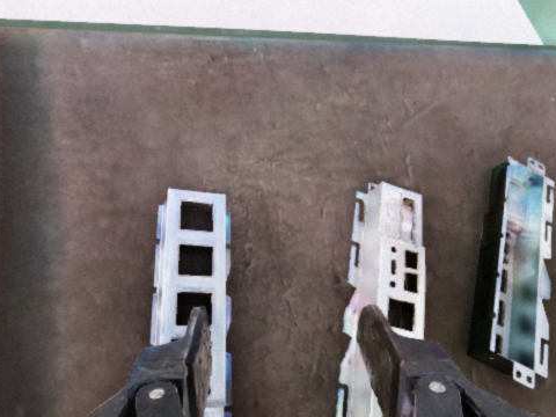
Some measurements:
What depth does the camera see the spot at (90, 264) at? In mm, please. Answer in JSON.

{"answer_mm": 196}

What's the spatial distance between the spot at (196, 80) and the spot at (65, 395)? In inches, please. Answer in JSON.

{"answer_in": 6.7}

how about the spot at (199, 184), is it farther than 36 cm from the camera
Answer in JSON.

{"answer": false}

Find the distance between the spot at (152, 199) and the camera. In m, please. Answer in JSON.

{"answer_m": 0.217}

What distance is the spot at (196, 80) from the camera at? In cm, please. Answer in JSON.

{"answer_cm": 25.2}

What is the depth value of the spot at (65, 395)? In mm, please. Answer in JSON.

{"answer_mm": 175}

